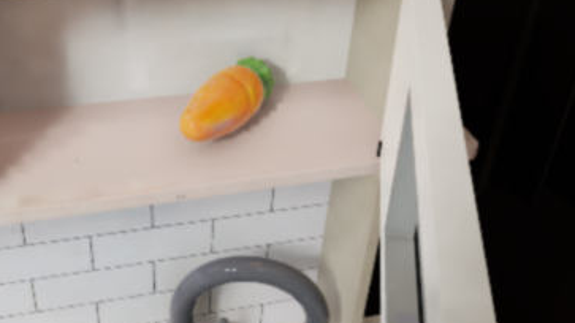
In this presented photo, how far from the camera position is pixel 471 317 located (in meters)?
0.186

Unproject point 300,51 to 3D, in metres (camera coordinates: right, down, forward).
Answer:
(0.008, -0.078, 0.489)

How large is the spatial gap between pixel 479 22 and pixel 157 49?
1.136m

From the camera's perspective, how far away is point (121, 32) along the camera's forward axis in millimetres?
436

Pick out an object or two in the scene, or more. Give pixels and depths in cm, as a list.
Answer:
- orange toy carrot (239, 84): 42.9 cm
- tap spout (205, 279): 52.7 cm

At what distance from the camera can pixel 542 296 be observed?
4.914ft

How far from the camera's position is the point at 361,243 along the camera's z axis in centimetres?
52.8

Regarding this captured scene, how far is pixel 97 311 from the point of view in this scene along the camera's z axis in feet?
1.881

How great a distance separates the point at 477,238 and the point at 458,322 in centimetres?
3.3

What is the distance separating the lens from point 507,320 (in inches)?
56.54

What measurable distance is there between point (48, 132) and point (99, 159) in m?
0.046

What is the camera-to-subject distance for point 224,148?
0.431m

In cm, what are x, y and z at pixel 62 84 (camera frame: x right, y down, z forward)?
(-15.1, -5.1, 44.4)

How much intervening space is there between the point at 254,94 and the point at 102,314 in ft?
0.859

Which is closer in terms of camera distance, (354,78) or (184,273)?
(354,78)

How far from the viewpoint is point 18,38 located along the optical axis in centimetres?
41.6
